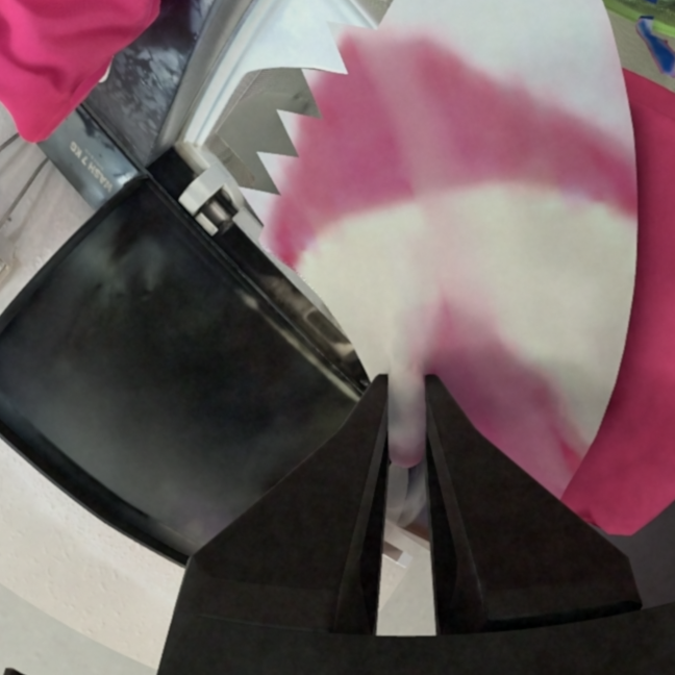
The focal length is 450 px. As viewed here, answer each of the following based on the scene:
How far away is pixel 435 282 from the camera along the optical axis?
0.345ft

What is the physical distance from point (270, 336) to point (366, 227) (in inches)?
15.15

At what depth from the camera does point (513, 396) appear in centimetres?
11.1

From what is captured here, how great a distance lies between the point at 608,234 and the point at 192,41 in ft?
0.86

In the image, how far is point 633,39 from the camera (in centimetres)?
40.1

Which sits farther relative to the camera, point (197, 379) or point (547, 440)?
point (197, 379)

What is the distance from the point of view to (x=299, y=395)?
19.84 inches

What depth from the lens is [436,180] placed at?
0.311ft

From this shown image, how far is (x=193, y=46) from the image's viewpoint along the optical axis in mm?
228

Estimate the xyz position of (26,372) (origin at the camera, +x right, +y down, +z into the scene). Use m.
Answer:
(-0.292, 0.034, 0.356)

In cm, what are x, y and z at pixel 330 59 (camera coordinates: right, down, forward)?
(-0.8, -16.4, 23.3)

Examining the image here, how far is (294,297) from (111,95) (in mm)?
294

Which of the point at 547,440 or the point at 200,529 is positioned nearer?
the point at 547,440

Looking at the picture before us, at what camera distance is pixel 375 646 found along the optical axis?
3.8cm

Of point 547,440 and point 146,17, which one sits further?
point 146,17

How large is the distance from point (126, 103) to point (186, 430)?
31.6cm

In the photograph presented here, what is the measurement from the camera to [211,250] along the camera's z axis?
456 mm
